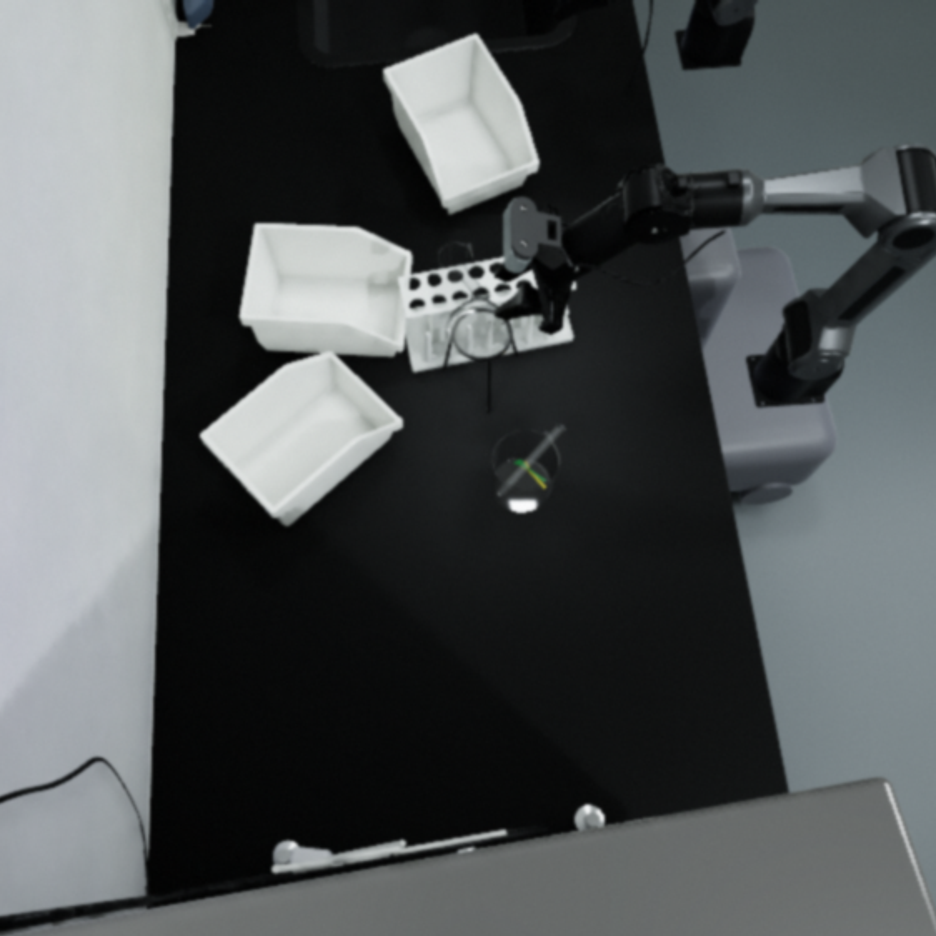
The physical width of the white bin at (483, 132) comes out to 18 centimetres.
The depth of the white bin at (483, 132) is 155 centimetres.
